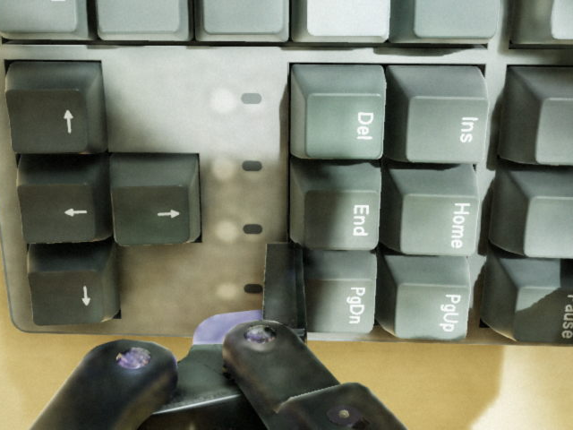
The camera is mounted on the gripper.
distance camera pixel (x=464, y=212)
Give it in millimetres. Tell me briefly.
In this image, the depth of pixel (x=464, y=212) is roughly 151 millimetres.
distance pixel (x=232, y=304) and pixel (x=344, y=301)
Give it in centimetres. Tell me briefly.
The Euclidean distance from pixel (x=232, y=304) to pixel (x=344, y=301) measures 2.7 centimetres.
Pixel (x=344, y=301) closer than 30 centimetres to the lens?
yes
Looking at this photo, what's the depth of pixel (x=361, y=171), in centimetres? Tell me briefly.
Looking through the camera, pixel (x=361, y=171) is about 15.7 centimetres away.
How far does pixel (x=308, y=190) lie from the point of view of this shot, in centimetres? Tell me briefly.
The depth of pixel (x=308, y=190) is 15.2 centimetres.
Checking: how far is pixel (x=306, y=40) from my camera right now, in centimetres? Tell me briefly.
The camera is separated from pixel (x=306, y=40) by 14.8 centimetres.
